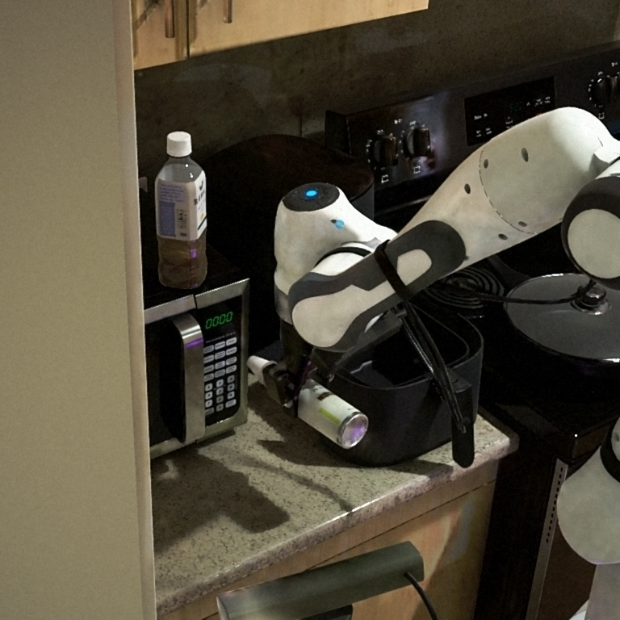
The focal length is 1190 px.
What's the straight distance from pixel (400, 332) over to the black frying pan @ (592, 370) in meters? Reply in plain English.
Looks like 0.3 metres.
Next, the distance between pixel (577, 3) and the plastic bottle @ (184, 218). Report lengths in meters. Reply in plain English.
It's about 1.2 metres.
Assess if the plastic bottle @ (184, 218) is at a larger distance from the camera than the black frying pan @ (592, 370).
no
